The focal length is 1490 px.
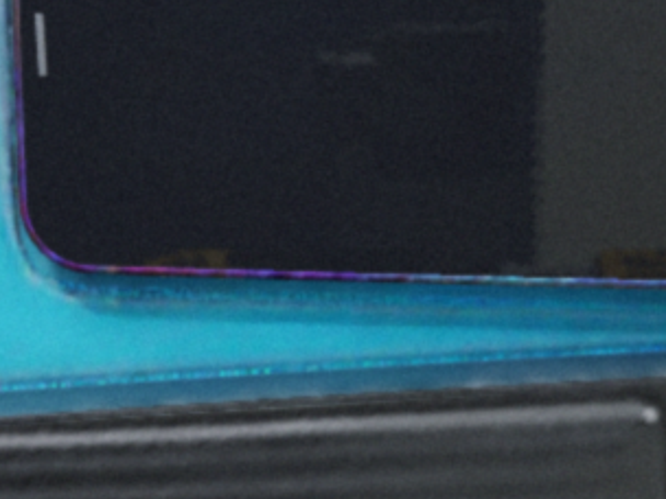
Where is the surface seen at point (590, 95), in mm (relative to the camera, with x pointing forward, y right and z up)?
(207, 35, 21)

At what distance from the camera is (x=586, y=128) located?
0.21 metres

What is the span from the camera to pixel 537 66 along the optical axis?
0.678ft

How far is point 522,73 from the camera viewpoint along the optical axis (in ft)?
0.68

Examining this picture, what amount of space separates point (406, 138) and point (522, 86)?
0.057ft

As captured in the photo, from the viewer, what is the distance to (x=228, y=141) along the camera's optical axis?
0.688 ft

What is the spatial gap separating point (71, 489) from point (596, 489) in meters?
0.07

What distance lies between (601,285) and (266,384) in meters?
0.05

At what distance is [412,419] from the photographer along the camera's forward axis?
7.71 inches

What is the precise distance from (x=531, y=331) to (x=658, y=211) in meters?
0.03

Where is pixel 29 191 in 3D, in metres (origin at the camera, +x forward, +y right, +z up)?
(0.212, -0.043, 0.008)

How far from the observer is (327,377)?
211mm

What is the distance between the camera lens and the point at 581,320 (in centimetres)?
22.0

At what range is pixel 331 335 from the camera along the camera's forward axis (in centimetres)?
22.2

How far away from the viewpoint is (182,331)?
0.22 m

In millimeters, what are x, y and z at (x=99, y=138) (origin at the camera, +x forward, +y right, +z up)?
(211, -33, 15)
